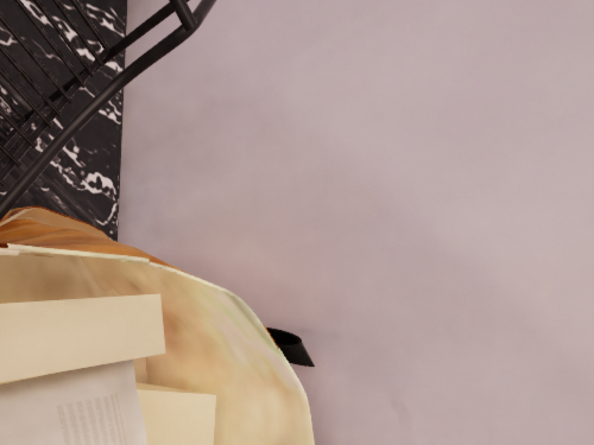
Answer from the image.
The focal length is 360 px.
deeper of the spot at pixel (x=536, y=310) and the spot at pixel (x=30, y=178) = The spot at pixel (x=536, y=310)
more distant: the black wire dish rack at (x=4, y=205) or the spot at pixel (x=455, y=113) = The spot at pixel (x=455, y=113)
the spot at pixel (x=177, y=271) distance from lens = 17.2 centimeters
